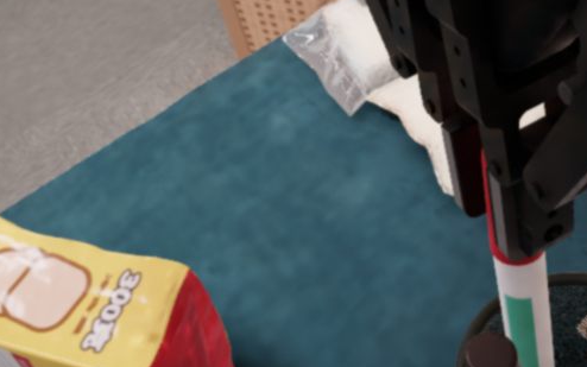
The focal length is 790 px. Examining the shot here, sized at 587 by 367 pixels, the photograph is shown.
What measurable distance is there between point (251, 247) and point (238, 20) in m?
0.959

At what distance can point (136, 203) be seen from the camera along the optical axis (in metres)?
0.520

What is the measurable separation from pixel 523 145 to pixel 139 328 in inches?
7.97

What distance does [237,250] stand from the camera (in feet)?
1.570

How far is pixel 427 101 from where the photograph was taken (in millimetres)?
229

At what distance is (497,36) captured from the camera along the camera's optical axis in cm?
17.4

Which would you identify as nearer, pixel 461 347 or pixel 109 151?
pixel 461 347

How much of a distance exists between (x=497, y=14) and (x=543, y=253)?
112 millimetres

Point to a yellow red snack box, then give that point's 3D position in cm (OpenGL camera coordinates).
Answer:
(20, 333), at (-12.2, -6.7, -35.2)

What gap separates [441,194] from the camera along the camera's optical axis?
0.472 meters

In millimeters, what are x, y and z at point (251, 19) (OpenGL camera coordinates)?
(-73, 284, -1365)

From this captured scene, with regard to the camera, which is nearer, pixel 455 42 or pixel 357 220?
pixel 455 42

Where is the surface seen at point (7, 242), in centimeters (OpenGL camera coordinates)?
(-14.1, -2.9, -38.7)

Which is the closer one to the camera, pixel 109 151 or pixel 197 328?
pixel 197 328

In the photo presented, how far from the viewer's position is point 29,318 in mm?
356

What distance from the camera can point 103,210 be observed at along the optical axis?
523 millimetres

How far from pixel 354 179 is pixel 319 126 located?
0.179 ft

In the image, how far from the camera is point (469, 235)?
449 millimetres
